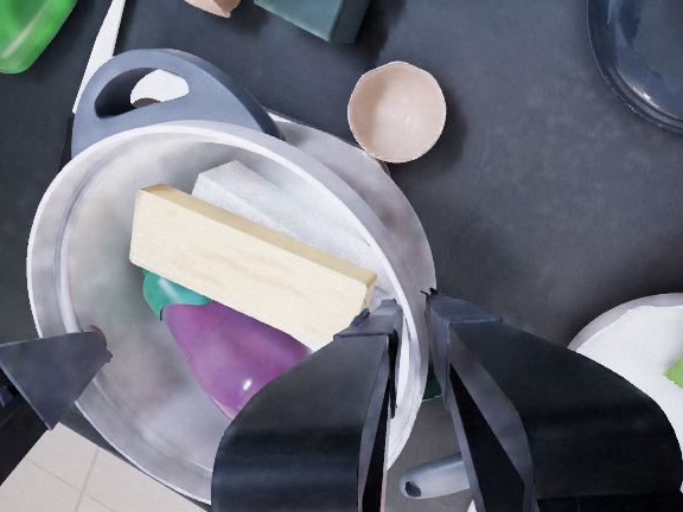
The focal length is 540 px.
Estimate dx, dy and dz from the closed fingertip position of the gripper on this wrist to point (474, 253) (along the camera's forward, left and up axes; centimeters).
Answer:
(13.0, -5.0, 1.5)

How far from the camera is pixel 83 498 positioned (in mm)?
1719

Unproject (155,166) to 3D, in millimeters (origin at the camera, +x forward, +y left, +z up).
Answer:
(175, 58, 28)

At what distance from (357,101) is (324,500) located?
20.5cm

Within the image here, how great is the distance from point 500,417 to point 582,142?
19.8 centimetres

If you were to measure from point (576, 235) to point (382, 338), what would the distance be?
0.180 metres

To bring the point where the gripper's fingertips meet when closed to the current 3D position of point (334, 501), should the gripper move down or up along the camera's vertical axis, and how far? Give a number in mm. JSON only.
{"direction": "down", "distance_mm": 18}

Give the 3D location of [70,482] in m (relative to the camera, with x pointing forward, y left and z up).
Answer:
(1.710, 0.812, -0.684)

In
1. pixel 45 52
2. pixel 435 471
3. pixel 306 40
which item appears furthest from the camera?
pixel 45 52

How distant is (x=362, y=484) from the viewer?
0.076 metres

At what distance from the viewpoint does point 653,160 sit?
9.30 inches

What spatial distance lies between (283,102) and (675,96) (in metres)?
0.180

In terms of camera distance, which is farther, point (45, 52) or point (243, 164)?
point (45, 52)

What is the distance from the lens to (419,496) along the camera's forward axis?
296mm

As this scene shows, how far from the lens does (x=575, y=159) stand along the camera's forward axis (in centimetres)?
24.7

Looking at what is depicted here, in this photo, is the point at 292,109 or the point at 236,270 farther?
the point at 292,109

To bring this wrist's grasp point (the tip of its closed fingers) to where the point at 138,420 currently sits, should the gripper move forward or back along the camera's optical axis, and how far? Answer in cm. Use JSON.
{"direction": "forward", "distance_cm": 3.5}

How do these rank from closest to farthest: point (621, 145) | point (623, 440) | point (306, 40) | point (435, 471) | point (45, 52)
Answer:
point (623, 440) → point (621, 145) → point (306, 40) → point (435, 471) → point (45, 52)

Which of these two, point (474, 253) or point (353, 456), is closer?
point (353, 456)

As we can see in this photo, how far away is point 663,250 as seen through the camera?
0.249 metres

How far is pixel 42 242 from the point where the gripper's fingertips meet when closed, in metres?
0.105

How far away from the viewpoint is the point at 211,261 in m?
0.164

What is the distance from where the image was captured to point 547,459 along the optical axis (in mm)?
69

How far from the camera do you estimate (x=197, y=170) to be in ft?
0.633

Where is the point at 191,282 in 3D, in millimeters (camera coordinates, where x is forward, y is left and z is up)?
(169, 45, -8)

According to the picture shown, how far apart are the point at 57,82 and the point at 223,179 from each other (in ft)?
0.666

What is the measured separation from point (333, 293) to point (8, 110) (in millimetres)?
280
